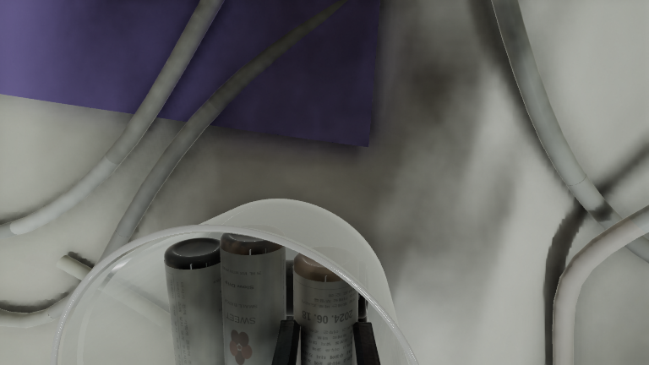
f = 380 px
Q: Distance of the grey cable at (515, 44) from the lens?
(A) 12.7 cm
(B) 3.7 cm
(C) 6.9 cm
A: A
Q: what depth is the point at (528, 198) at
(A) 15.8 cm
(B) 31.1 cm
A: A
Q: Which one is less deep in the scene, the point at (93, 40) or the point at (631, 79)?
(A) the point at (93, 40)
(B) the point at (631, 79)
A: B
